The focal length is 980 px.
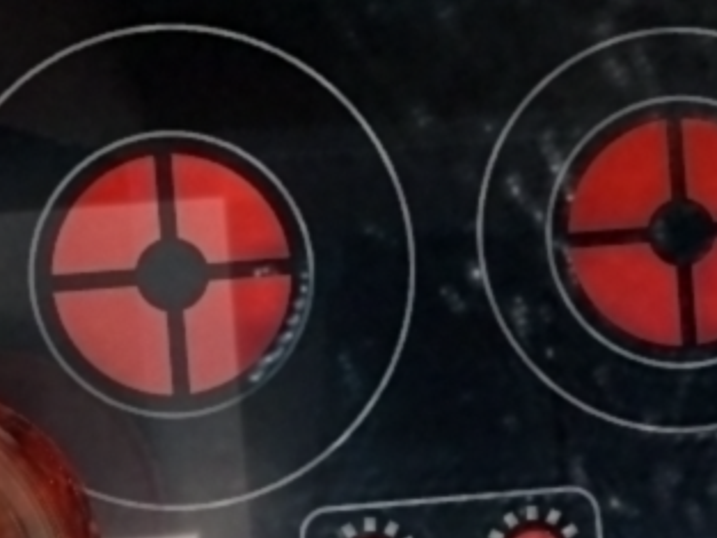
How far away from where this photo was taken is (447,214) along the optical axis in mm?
219

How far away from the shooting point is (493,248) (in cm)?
21.8

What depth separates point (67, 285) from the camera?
22.7 centimetres

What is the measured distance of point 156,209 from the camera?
0.737ft

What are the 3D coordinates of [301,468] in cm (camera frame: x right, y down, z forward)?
(-1.2, 4.5, 22.3)

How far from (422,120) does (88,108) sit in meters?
0.074

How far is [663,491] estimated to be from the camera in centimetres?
21.5

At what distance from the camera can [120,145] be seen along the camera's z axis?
0.738ft

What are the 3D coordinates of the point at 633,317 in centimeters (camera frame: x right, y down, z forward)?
(6.2, 1.1, 21.5)

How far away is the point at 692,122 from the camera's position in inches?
8.37

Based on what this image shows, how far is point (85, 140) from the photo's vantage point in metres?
0.226

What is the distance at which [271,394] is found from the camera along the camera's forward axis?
22.3 centimetres

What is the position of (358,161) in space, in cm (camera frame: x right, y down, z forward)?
(0.1, -2.4, 22.0)
